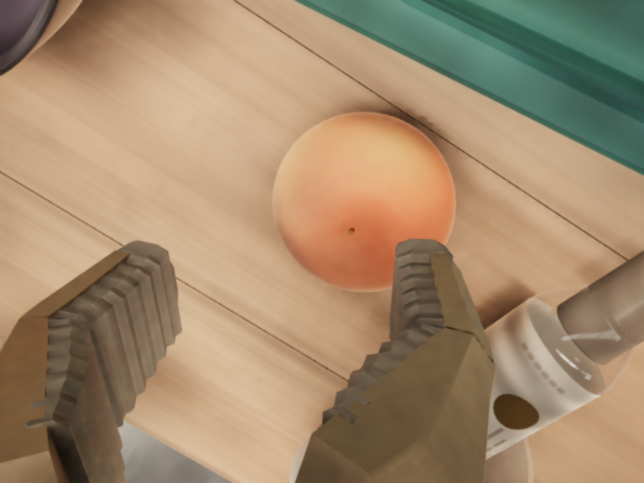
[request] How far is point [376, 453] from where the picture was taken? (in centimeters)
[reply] 9.2
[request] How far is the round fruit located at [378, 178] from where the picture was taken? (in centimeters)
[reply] 19.0
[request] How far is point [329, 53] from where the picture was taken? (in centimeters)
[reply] 22.7
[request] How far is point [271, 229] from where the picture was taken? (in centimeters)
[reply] 27.9
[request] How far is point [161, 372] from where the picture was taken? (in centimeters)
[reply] 35.7
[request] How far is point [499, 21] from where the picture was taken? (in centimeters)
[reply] 19.9
